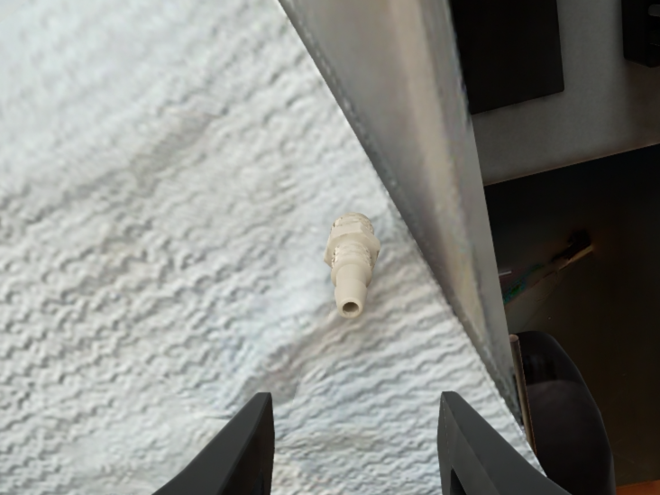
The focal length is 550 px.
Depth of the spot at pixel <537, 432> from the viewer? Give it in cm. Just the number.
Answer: 98.8
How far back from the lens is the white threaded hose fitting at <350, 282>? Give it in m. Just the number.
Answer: 0.132
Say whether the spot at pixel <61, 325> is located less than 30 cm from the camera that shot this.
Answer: yes
